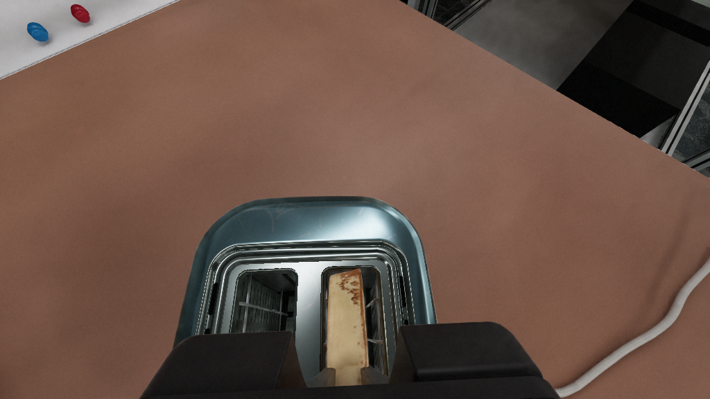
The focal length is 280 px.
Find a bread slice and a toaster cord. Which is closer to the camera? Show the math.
Bread slice: at (347, 296), depth ~ 14.6 cm
Toaster cord: at (577, 387), depth ~ 29.8 cm
Compare the depths: 14.6 < 29.8
Answer: bread slice
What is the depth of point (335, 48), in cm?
53.2
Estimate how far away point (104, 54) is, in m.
0.504
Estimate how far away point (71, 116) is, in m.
0.441
